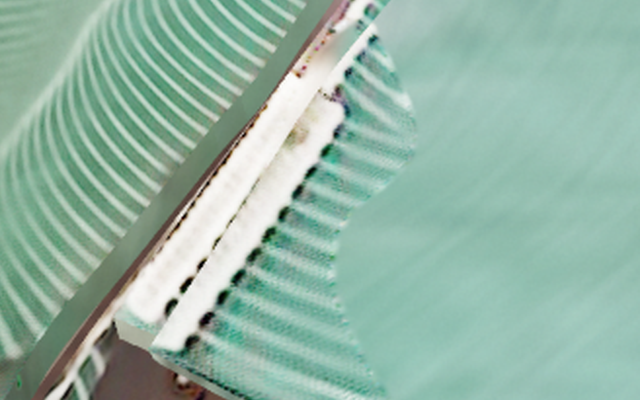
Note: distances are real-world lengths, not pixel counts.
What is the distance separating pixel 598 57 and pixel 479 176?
7.7 centimetres

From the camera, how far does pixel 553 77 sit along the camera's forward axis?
1.833ft

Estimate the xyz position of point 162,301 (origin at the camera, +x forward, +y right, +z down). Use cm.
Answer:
(53.5, -6.0, 3.9)

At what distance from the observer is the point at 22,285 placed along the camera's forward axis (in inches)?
24.64

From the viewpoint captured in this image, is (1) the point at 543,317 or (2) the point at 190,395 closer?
(1) the point at 543,317

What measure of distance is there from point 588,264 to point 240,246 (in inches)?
5.12

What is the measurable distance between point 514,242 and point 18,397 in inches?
9.08

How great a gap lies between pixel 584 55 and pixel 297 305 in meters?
0.161

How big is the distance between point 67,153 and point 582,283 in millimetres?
278

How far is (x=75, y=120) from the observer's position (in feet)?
2.230

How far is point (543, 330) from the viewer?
49.0 centimetres

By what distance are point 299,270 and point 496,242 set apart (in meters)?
0.074

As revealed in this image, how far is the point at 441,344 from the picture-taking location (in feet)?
1.614

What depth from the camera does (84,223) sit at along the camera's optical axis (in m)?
0.642

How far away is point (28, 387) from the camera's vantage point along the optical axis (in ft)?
2.001

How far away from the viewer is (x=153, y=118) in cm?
67.5

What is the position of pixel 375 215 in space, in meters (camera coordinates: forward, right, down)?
(0.528, 0.021, 0.006)

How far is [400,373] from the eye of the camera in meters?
0.487

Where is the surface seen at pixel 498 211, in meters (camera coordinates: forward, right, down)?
(0.523, 0.067, 0.004)
